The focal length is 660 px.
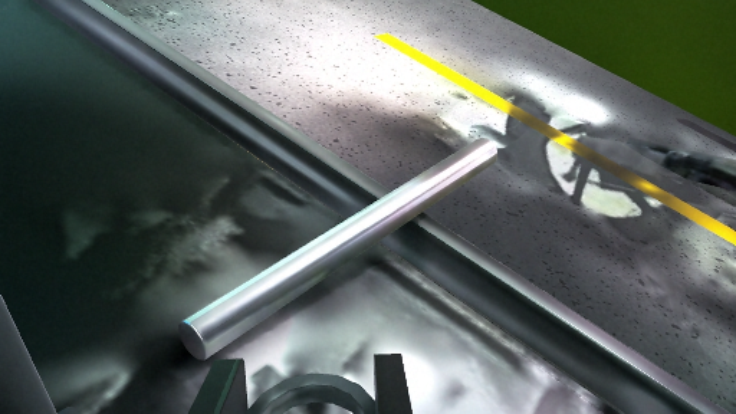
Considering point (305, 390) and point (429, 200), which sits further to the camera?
point (429, 200)

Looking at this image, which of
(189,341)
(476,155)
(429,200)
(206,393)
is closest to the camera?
(206,393)

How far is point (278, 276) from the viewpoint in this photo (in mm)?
236

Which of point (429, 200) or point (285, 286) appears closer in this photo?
point (285, 286)

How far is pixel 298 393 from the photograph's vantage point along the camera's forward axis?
0.163 metres

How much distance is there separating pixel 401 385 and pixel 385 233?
13.9 cm

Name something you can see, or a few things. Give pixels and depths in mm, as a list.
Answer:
- ring spacer [355,404]: 160 mm
- shiny silver rod [242,314]: 222 mm

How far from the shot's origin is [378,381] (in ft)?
0.461

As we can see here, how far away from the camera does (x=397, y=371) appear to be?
14.5 cm

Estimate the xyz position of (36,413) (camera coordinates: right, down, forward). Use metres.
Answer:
(-0.075, 0.047, 0.150)

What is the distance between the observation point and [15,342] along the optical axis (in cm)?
14.5

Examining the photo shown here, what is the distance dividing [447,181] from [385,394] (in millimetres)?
178

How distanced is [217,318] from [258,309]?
0.60 inches

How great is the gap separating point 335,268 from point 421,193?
5.8 cm

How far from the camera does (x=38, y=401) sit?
0.150 metres

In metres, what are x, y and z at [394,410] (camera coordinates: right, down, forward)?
(0.005, 0.040, 0.128)

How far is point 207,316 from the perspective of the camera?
217 mm

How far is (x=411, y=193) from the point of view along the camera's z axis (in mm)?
287
